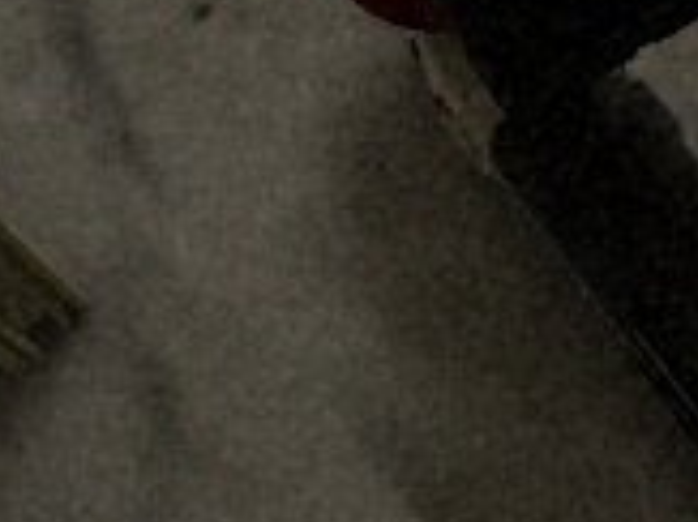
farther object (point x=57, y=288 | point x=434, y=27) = Point x=57, y=288.
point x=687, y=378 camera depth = 342 mm.
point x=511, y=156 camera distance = 388 mm.
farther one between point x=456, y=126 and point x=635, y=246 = Point x=456, y=126.
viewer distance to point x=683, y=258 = 343 mm.
